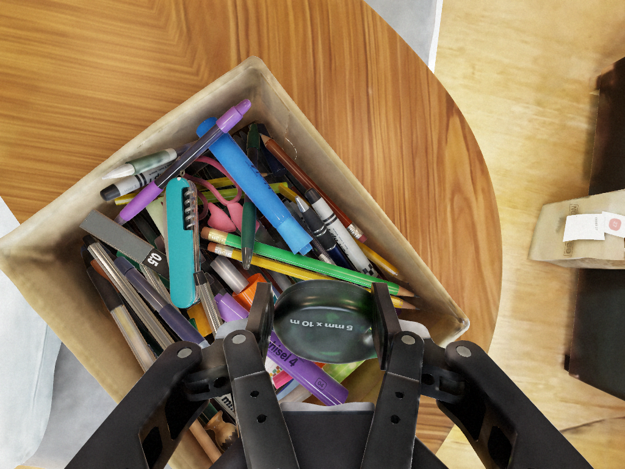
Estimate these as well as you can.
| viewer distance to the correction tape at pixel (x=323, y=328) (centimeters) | 18.0 |
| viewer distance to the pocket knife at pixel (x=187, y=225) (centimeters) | 25.8 |
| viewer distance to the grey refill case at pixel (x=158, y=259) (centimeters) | 27.2 |
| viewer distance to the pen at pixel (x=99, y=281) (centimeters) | 26.8 |
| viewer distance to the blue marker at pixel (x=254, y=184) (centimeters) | 26.5 |
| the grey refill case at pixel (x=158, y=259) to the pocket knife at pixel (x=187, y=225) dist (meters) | 0.038 |
